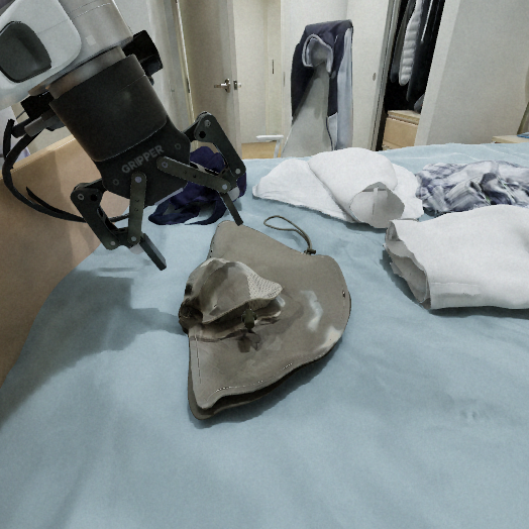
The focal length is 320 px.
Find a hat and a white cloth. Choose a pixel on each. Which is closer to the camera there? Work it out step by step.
Hat: pixel (262, 317), depth: about 34.8 cm
White cloth: pixel (304, 184), depth: about 71.5 cm
Compare the depths: 34.8 < 71.5
Closer: hat
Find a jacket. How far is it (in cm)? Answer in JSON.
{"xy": [320, 45], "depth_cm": 180.5}
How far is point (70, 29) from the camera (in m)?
0.195
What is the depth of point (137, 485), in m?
0.209
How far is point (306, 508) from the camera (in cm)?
20.9
